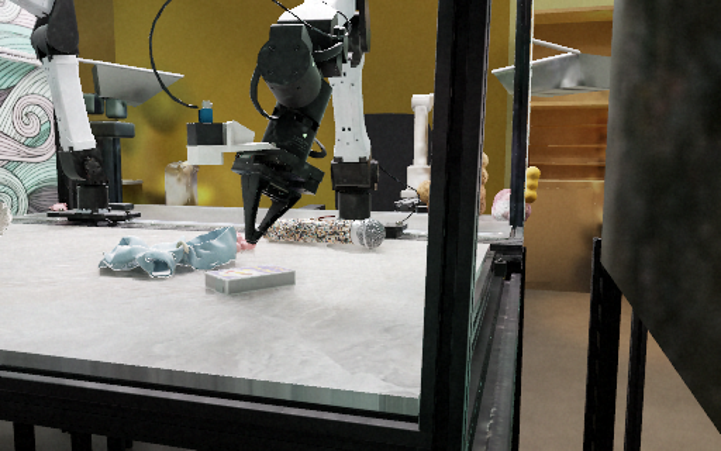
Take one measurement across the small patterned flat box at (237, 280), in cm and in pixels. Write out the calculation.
True size ≈ 10.2 cm
Edge pixels: (205, 285), (295, 273)
Size in the image = √((295 - 205)² + (285 - 273)²) = 91 px
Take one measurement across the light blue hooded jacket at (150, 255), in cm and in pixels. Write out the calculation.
True size ≈ 17.4 cm
Edge pixels: (100, 261), (236, 247)
Size in the image = √((236 - 100)² + (261 - 247)²) = 137 px
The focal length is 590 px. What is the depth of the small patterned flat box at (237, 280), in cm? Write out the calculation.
Distance = focal length · true size / size in the image = 590 · 10.2 / 91 = 66.1 cm
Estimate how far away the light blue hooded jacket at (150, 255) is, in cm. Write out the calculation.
Distance = focal length · true size / size in the image = 590 · 17.4 / 137 = 74.9 cm
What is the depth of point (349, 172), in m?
1.086
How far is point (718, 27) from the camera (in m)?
0.516
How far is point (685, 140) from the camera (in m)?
0.615
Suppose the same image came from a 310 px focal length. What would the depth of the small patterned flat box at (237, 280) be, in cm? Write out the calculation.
Distance = focal length · true size / size in the image = 310 · 10.2 / 91 = 34.7 cm
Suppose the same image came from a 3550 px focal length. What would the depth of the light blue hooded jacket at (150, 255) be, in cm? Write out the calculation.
Distance = focal length · true size / size in the image = 3550 · 17.4 / 137 = 450.9 cm
